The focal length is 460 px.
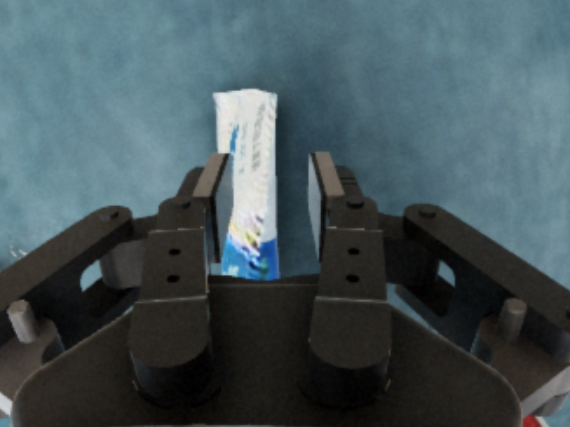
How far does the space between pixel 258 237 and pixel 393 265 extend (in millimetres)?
131

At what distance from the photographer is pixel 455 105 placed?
10.20 inches

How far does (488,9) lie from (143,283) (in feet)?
0.861

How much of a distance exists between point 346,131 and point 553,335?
0.666 feet

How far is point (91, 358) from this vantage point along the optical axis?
0.229 feet

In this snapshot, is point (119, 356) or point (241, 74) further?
point (241, 74)

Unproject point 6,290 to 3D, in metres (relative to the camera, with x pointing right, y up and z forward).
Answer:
(-0.058, -0.017, 0.082)

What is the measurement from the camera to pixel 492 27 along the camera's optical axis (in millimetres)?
246

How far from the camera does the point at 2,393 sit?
0.222ft

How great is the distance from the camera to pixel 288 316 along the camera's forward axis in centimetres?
8.1

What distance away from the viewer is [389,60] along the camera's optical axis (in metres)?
0.252

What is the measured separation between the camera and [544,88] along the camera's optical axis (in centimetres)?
25.6

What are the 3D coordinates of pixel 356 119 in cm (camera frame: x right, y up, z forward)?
(4.2, 5.5, 26.1)

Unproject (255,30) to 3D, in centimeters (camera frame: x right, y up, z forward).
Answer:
(-1.7, 10.5, 24.7)

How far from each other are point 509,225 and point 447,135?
0.079 metres

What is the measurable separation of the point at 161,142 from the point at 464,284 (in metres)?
0.211

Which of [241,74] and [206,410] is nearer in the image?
[206,410]

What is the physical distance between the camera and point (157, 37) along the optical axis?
0.809 ft

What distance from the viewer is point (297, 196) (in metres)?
0.273

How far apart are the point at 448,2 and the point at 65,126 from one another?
0.249 meters
